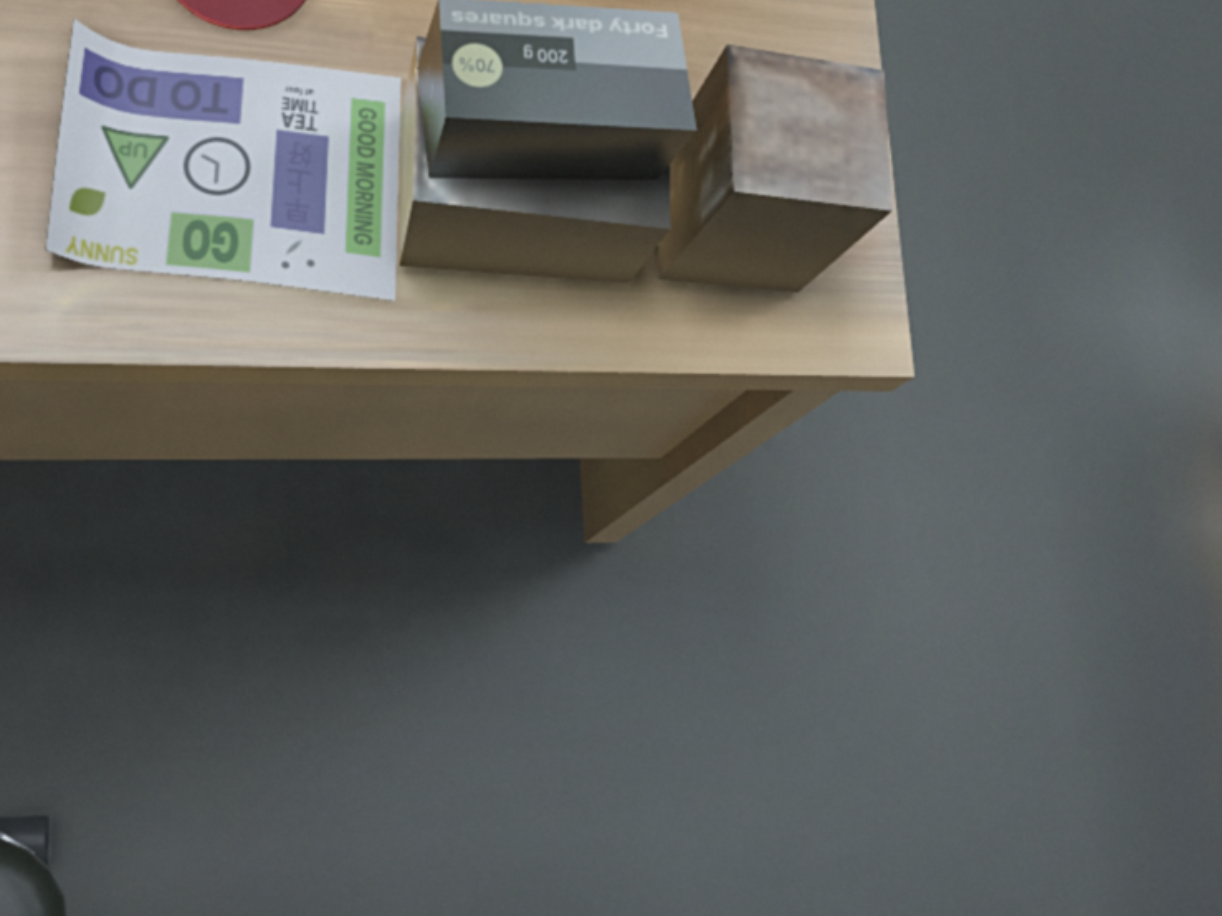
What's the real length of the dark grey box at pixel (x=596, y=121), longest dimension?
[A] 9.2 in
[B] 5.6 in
[B] 5.6 in
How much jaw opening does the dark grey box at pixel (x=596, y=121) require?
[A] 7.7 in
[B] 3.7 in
[B] 3.7 in
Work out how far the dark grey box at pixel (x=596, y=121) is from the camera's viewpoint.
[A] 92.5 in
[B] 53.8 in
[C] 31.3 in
[C] 31.3 in
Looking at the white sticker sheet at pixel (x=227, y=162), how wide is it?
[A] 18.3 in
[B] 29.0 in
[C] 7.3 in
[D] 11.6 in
[C] 7.3 in
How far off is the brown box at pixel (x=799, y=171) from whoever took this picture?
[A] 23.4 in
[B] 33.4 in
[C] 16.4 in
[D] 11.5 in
[B] 33.4 in
